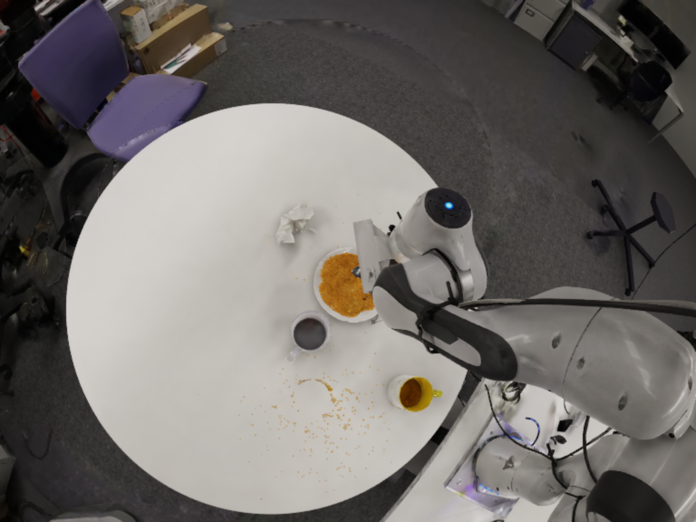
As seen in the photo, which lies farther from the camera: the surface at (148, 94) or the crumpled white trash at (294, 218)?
The surface at (148, 94).
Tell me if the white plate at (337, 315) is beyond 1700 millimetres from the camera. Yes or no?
No.
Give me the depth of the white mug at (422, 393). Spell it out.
Seven hundred four millimetres.
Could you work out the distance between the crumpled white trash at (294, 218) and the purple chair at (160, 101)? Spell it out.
Nine hundred fifty-nine millimetres.
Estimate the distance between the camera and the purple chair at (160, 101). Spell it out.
One thousand one hundred six millimetres.
